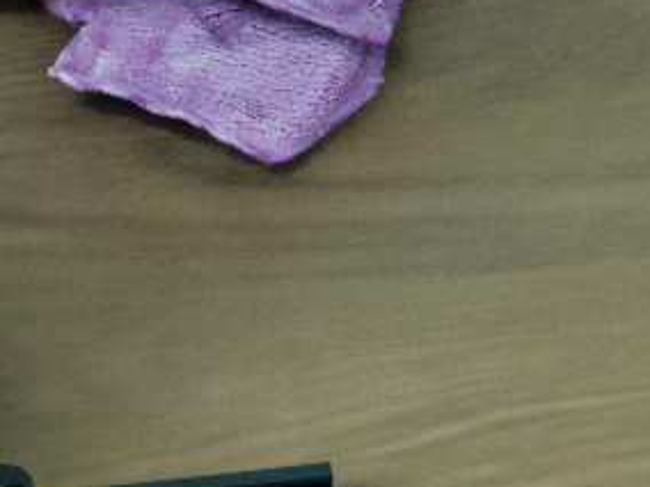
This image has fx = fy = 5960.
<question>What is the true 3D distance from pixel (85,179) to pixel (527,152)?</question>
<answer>About 0.5 ft</answer>
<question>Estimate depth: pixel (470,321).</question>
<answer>About 6.2 ft</answer>
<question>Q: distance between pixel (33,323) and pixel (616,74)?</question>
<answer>About 0.8 ft</answer>
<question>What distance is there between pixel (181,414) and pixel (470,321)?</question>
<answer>About 0.3 ft</answer>
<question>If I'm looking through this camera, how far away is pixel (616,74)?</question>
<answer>About 6.6 ft</answer>
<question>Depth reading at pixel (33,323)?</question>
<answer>About 6.3 ft</answer>
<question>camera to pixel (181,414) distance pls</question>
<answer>About 6.1 ft</answer>
